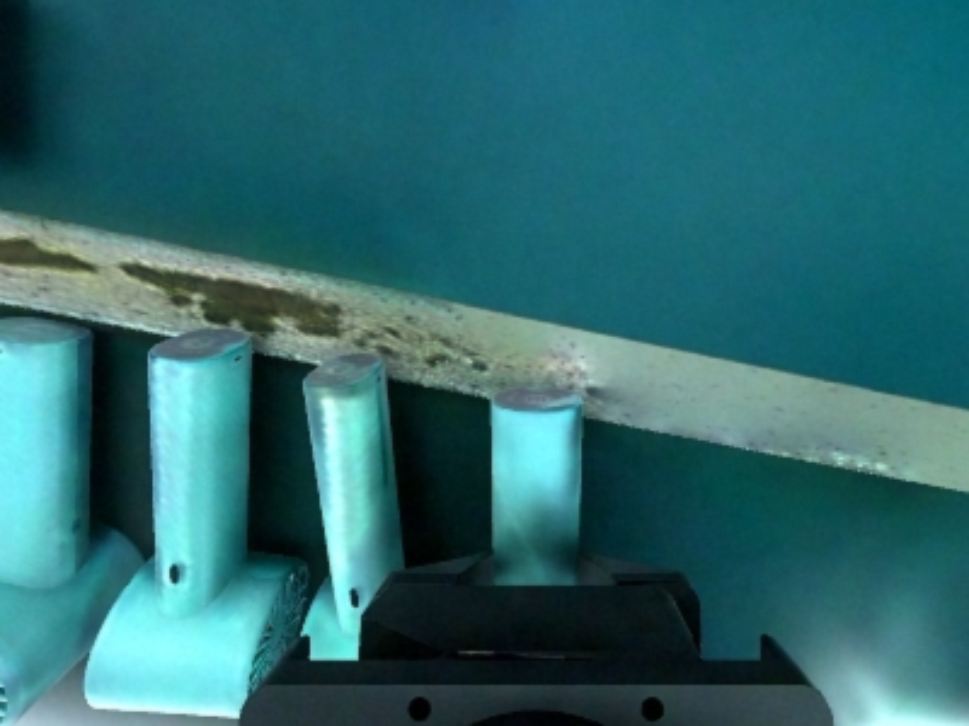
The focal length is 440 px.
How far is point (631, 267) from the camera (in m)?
0.159
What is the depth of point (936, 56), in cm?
13.7
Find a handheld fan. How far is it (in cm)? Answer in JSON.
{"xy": [551, 427], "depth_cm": 13.9}
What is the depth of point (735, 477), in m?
0.188
